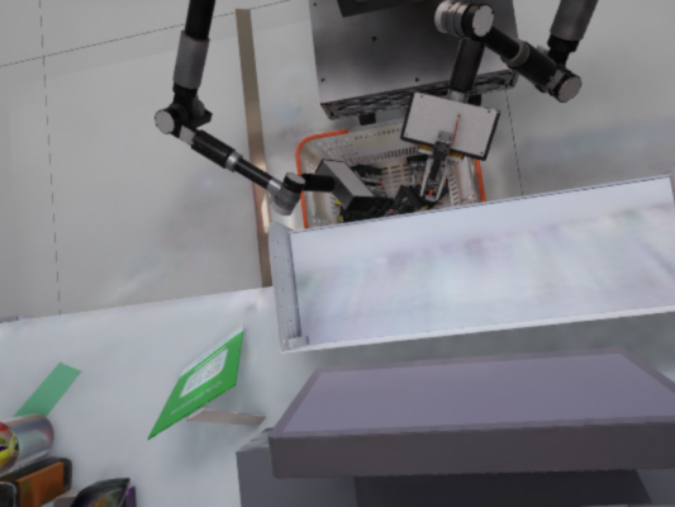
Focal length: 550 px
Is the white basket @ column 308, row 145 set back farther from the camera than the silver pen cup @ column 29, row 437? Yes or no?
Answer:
yes
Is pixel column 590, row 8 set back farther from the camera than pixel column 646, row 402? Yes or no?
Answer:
yes
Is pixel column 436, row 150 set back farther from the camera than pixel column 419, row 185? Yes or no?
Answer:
no
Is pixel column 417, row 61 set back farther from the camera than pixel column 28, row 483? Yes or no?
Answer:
yes
